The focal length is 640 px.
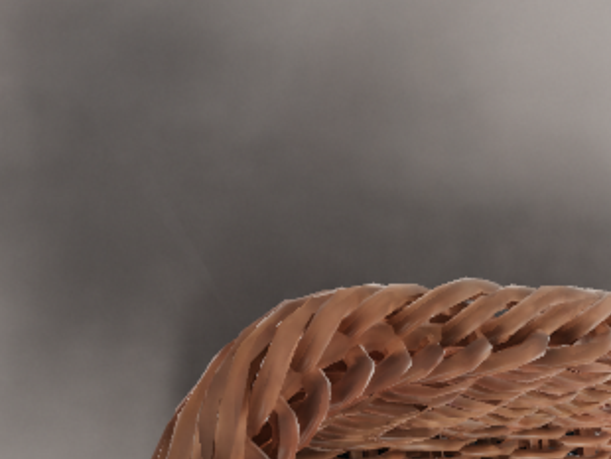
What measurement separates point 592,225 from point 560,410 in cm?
13.9

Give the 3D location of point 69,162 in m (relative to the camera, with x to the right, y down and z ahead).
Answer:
(-0.062, -0.018, 0.164)

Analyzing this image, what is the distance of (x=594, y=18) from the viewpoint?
298 mm

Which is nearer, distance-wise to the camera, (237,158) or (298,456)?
(298,456)

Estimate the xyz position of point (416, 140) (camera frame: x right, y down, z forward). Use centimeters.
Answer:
(3.7, -3.0, 23.6)

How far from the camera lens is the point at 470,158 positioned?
0.822 feet

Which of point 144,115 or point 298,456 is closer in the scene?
point 298,456

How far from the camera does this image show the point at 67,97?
16.5cm

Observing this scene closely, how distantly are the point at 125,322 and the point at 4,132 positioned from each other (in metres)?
0.058

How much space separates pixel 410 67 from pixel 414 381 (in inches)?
6.65

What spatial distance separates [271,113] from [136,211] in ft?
0.178

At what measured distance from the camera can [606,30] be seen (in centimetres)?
30.3

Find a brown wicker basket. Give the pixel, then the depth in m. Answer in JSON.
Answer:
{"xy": [562, 353], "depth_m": 0.107}

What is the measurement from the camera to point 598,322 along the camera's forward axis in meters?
0.114

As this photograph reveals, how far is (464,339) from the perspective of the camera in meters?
0.098

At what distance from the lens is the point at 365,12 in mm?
226

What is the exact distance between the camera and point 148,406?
171 mm
